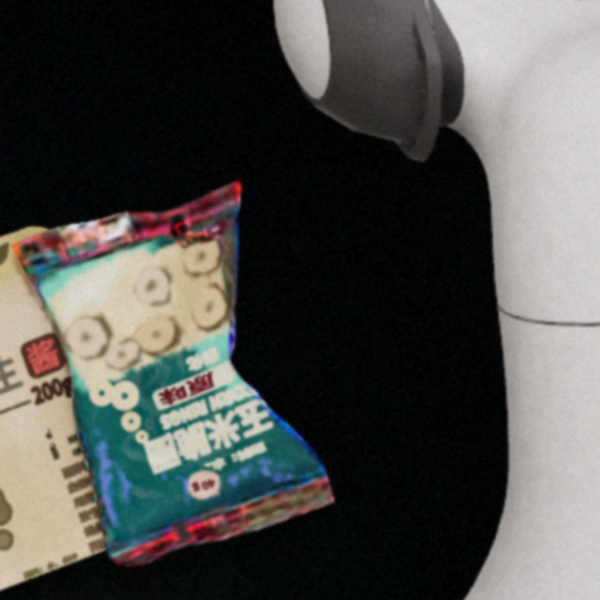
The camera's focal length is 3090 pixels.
[request] i need the depth for the snack bag at <121, 333>
Measure in m.
[reply] 1.67
[request] Range to pixel <130, 257> in m?
[reply] 1.69
[request] If you measured straight from pixel <590, 38> to the snack bag at <121, 333> with a ruler, what would you get in m?
[reply] 0.48
